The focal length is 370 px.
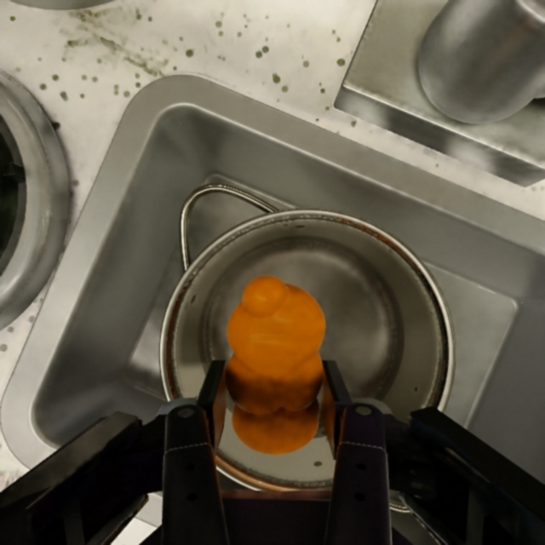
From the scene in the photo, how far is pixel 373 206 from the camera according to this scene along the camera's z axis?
18.2cm

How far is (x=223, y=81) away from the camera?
0.164 meters

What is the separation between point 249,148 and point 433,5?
0.301 ft

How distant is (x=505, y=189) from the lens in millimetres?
160

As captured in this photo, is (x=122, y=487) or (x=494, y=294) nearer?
(x=122, y=487)

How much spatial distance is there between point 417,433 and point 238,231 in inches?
4.14

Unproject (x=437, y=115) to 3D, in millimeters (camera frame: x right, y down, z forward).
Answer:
(64, -61, 144)

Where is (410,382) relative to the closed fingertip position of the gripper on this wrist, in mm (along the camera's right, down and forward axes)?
(71, 9, 30)

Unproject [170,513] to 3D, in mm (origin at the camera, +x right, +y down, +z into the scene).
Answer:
(-20, 47, 72)

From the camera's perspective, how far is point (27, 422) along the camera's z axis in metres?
0.161

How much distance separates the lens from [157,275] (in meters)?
0.221

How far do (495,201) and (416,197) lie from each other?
33 millimetres

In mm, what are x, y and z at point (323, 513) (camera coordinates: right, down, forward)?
(11, 52, 80)

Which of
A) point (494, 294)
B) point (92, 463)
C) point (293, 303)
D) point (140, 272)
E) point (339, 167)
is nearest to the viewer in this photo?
point (92, 463)

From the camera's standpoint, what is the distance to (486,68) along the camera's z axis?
113mm

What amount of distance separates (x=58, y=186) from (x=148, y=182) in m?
0.037

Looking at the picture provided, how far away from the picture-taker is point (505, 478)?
0.086 metres

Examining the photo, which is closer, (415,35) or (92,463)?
(92,463)

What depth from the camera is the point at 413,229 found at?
18.8 cm

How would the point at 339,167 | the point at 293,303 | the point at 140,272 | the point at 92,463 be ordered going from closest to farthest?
1. the point at 92,463
2. the point at 293,303
3. the point at 339,167
4. the point at 140,272

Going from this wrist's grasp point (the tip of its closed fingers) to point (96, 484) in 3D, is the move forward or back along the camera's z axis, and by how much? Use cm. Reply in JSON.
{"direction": "back", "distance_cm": 6.3}

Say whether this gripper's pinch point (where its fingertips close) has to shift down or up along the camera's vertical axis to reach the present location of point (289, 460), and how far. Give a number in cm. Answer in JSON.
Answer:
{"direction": "down", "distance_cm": 4.8}

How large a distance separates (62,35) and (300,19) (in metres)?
0.106

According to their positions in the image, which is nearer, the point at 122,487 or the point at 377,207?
the point at 122,487

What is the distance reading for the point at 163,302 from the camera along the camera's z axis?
0.230m

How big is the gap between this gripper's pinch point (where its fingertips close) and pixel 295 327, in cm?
3.9

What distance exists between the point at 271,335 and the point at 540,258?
122mm
